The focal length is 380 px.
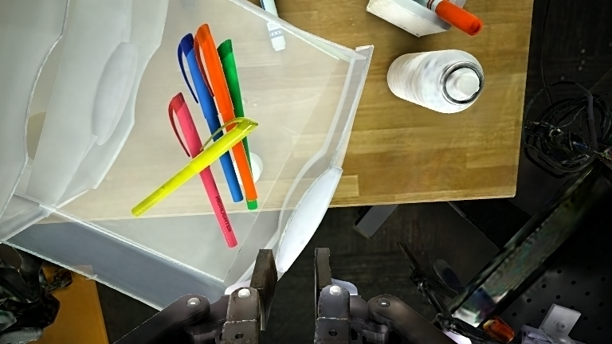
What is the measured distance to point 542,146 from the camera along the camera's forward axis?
20.52 inches

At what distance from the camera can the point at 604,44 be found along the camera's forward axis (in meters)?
1.143

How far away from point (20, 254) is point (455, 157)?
0.936 meters

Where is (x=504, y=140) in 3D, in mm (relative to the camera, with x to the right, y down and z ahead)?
(235, -37, 456)

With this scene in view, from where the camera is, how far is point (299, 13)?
419 mm

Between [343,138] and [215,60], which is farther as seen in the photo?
[215,60]

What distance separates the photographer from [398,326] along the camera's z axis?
137 mm

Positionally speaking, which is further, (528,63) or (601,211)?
(528,63)

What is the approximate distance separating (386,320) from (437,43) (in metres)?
0.366

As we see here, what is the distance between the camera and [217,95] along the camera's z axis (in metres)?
0.287

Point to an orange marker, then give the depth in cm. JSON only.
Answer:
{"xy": [242, 161], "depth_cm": 30.2}

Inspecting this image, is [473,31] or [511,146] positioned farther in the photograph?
[511,146]

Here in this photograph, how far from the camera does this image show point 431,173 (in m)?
0.468

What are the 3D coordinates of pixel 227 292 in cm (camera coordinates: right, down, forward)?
(-3.4, 5.2, 16.6)

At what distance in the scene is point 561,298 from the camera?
18.88 inches

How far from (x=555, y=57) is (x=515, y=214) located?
2.514 feet

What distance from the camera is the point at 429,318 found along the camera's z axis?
1405mm

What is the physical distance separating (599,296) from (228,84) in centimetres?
51.5
